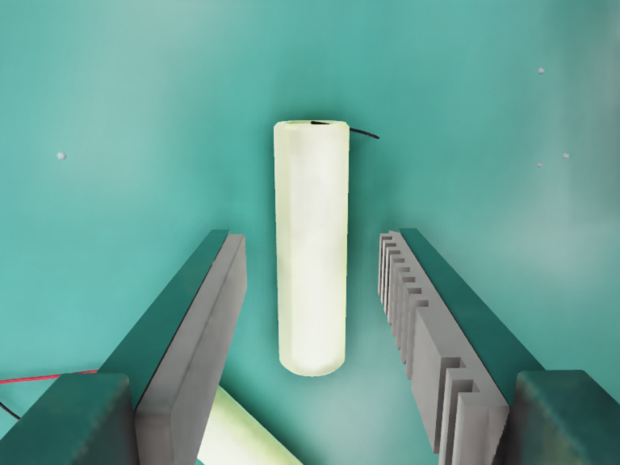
I'm checking: the yellow green tube at (317, 332) further than 2 inches from the camera?
Answer:
Yes.
What depth does the camera see the point at (485, 197) at (inches)?
Answer:
4.2 inches.
Pick the farther one: the point at (166, 320) or the point at (73, 345).
Answer:
The point at (73, 345).
Depth reading at the point at (237, 194) (inches)?
Answer:
4.1 inches.
What is the distance between the point at (421, 69) and the yellow green tube at (317, 332), measured point to point (inches)?
Answer:
2.2 inches.
How far off is the point at (72, 85) from whoever took this picture (inches)?
Answer:
3.9 inches.
